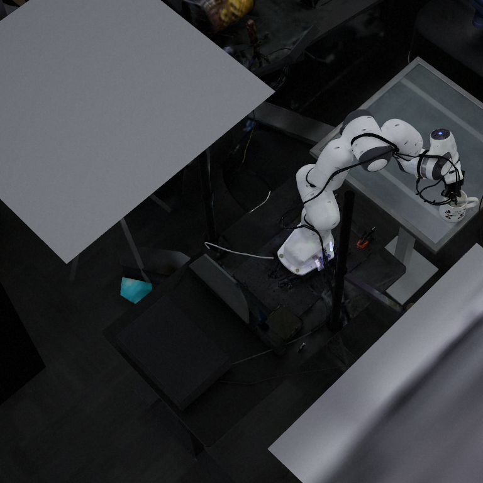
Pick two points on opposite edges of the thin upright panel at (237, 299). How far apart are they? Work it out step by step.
Physical size ≈ 32.7 cm
Edges: (196, 260), (262, 323)
Size in the image = sqrt((262 - 196)^2 + (323 - 260)^2) = 91 px
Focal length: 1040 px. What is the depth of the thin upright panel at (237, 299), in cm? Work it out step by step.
Depth = focal length * physical size / size in the image = 1040 * 32.7 / 91 = 373.7 cm
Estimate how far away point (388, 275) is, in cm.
391.1
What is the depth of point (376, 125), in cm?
338.1
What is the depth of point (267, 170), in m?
4.808
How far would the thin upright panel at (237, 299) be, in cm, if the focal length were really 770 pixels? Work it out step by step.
Depth = focal length * physical size / size in the image = 770 * 32.7 / 91 = 276.7 cm
